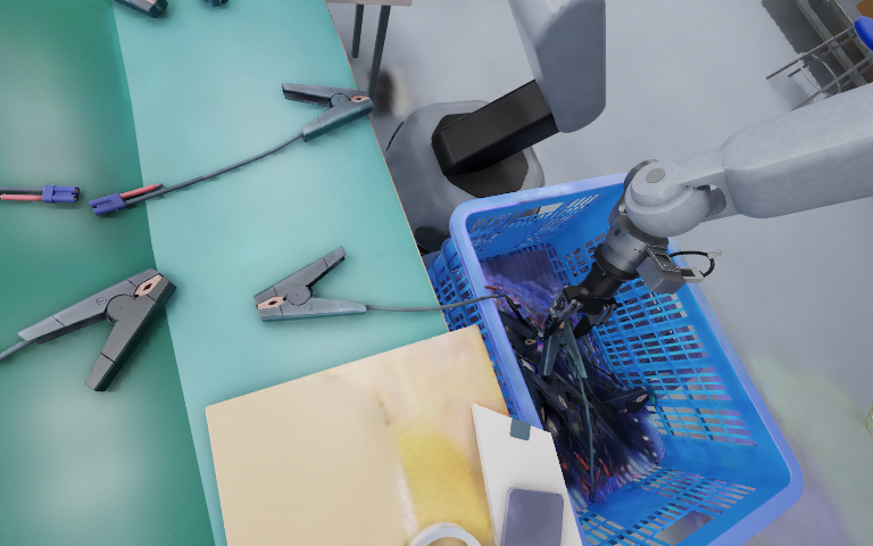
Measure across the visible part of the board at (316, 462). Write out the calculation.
Physical span ≈ 26.4 cm
Edges: (217, 479), (476, 436)
Span in the image = sqrt((476 - 217)^2 + (479 - 436)^2) = 263 px
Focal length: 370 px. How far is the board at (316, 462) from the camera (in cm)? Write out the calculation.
Distance = focal length * physical span / span in the image = 370 * 26.4 / 263 = 37.1 cm
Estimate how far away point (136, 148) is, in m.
0.444
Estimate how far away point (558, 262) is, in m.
1.008
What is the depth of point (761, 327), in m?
1.759
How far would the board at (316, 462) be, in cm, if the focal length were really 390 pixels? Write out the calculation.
Distance = focal length * physical span / span in the image = 390 * 26.4 / 263 = 39.1 cm
